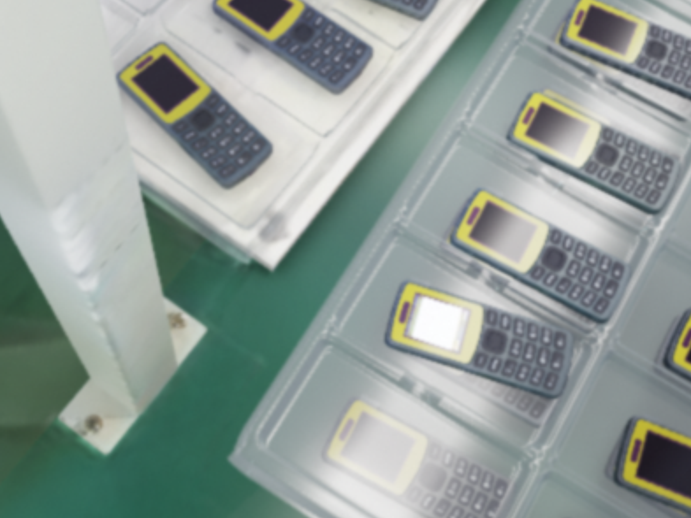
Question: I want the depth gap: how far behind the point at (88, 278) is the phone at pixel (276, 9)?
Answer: 333 millimeters.

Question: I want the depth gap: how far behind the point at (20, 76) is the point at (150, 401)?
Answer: 386 millimeters.

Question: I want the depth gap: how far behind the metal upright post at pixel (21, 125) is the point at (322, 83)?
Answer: 445 millimeters.

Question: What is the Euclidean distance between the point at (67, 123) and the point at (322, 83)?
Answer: 435 millimeters.

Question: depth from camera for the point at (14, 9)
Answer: 247 millimeters.

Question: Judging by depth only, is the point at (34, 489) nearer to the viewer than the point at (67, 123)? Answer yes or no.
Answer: No.

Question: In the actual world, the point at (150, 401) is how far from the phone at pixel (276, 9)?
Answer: 304 millimeters.

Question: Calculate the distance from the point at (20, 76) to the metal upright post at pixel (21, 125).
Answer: 21 millimeters.

